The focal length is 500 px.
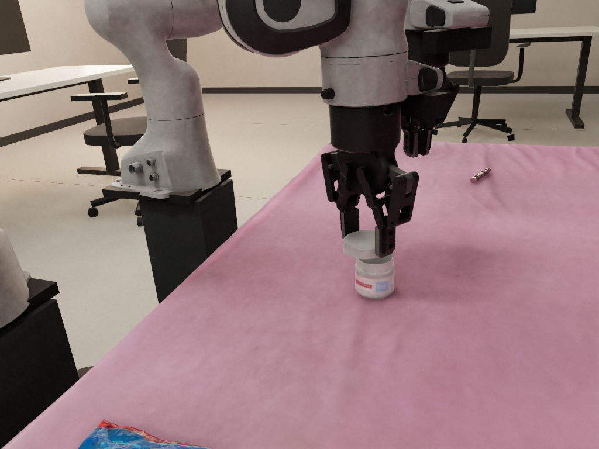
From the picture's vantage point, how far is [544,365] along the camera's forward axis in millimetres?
483

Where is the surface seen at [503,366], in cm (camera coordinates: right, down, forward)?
(19.7, 13.7, 48.5)

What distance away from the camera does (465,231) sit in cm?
76.8

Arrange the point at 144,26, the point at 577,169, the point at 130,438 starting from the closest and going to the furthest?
1. the point at 130,438
2. the point at 144,26
3. the point at 577,169

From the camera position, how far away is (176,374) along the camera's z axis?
0.501 metres

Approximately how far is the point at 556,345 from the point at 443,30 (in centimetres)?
37.8

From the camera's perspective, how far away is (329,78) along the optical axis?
0.497 meters

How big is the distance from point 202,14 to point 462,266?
628 mm

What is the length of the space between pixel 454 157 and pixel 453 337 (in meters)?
0.682

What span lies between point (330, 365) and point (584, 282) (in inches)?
13.66

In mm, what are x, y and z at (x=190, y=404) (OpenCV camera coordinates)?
(-99, 165, 461)

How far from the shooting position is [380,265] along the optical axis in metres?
0.590

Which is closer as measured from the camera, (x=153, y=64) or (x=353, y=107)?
(x=353, y=107)

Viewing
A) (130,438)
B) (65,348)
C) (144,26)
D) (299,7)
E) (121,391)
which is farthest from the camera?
(144,26)

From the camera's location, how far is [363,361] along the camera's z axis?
0.503 meters

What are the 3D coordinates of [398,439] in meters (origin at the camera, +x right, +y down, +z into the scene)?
(0.081, 0.175, 0.411)

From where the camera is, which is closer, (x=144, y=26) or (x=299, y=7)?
(x=299, y=7)

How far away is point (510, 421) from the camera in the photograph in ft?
1.386

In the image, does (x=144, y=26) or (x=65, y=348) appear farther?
(x=144, y=26)

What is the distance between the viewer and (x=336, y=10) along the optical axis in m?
0.439

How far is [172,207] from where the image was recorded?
987 millimetres

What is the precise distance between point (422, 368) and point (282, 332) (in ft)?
0.507

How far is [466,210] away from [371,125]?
0.410 metres
